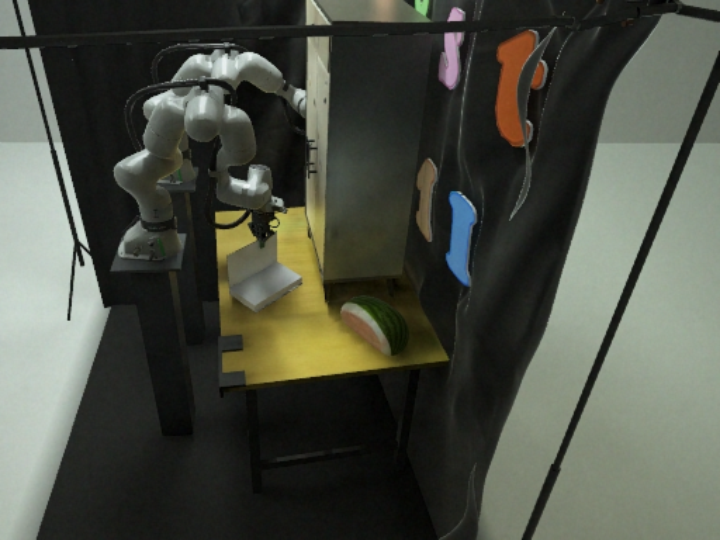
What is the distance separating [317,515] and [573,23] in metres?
2.076

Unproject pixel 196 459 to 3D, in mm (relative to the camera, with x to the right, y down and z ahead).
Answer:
(-721, 832, 2534)

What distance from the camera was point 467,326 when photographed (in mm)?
1823

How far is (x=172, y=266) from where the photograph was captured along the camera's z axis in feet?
6.771

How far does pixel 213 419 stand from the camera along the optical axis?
271.8 cm

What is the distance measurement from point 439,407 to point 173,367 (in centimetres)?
109.8

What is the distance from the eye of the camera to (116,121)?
2758 mm

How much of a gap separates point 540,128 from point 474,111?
1.034 feet

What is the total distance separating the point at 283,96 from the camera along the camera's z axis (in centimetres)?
252.9

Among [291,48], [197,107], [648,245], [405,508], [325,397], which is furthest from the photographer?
[325,397]

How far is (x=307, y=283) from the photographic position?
7.919 ft

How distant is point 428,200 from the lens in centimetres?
200.2

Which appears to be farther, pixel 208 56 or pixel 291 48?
pixel 291 48

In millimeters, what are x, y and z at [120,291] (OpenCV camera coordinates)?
(-1381, 126, 3317)

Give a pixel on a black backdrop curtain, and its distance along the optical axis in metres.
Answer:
[521,96], 1.022 metres

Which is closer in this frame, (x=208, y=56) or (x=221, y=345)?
(x=221, y=345)

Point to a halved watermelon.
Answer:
(386, 333)

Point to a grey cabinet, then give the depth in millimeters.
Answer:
(356,182), 2004 millimeters

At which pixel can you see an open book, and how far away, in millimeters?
(255, 269), 2361 millimeters

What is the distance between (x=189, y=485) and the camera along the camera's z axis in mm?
2424

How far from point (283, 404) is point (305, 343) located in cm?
83.3
